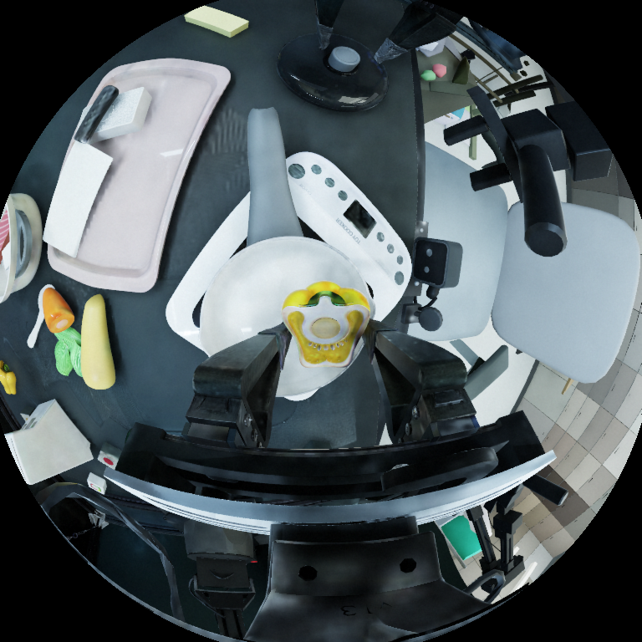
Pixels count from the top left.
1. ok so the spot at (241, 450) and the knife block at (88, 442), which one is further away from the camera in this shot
The knife block at (88, 442), it's more distant.
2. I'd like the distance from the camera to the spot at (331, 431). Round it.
Roughly 0.29 m from the viewpoint.
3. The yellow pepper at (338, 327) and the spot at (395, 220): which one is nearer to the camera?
Should be the yellow pepper at (338, 327).
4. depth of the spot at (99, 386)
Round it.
The depth is 0.15 m.
